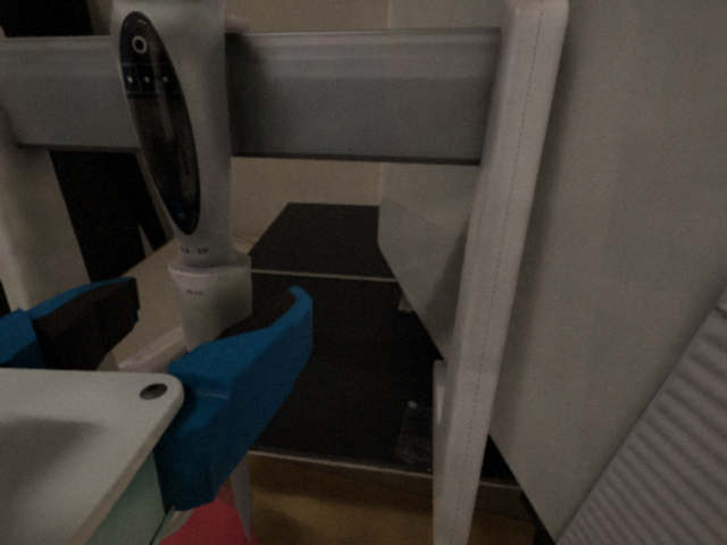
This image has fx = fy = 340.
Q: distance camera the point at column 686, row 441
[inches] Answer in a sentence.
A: Looking through the camera, the point at column 686, row 441 is about 4.0 inches away.
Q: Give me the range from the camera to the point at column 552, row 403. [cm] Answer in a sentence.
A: In camera coordinates, the point at column 552, row 403 has a depth of 16.6 centimeters.
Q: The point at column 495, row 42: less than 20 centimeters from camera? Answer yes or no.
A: Yes
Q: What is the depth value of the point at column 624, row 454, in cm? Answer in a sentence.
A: In camera coordinates, the point at column 624, row 454 has a depth of 12.2 centimeters.
